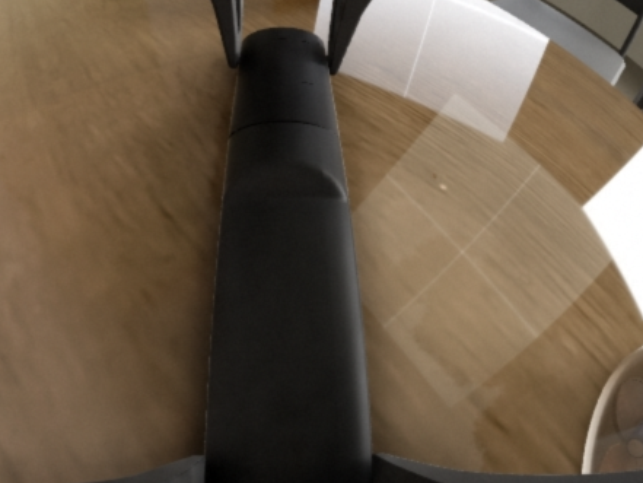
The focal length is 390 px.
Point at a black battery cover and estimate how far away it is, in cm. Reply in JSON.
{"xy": [287, 69], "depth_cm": 14.7}
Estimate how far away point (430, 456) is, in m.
0.08
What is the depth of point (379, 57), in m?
0.18
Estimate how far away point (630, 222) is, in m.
0.12
